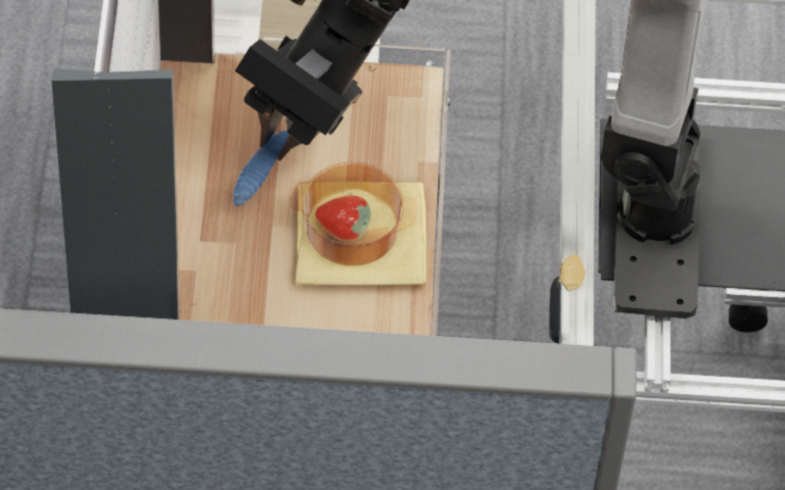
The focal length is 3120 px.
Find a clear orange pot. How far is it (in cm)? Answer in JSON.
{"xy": [347, 252], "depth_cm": 262.6}
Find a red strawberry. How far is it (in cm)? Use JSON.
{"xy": [353, 226], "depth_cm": 263.2}
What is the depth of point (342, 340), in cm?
233.7
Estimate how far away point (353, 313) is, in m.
2.630
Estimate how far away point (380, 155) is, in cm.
272.4
